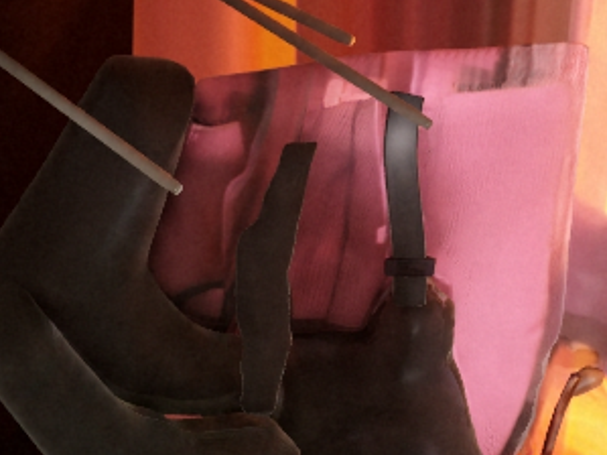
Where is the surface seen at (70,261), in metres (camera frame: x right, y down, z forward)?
(-0.170, 0.024, 2.093)

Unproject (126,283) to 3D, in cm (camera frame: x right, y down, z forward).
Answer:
(-13.0, 4.1, 211.1)

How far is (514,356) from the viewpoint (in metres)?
2.352

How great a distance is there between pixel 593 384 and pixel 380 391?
14.29 inches

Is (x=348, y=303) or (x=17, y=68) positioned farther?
(x=348, y=303)

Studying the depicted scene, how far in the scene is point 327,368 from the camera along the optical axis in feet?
7.399

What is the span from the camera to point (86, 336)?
2115 mm

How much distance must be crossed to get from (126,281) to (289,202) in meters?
0.137

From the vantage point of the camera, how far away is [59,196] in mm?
2126

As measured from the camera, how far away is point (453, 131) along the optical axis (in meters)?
2.236

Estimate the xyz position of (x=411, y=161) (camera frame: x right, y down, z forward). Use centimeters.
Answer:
(8.1, -5.0, 215.3)

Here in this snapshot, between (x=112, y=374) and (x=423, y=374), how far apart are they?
0.841 ft

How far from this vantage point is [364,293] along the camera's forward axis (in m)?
2.271

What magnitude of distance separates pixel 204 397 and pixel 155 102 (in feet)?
0.768

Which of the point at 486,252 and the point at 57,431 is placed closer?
the point at 57,431

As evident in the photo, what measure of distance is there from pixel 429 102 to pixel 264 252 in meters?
0.212

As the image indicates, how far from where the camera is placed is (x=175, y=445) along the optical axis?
2.108m

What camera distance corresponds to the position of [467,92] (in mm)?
2223

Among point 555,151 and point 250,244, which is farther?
point 555,151

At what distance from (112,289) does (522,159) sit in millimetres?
381

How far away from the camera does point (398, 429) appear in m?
2.228
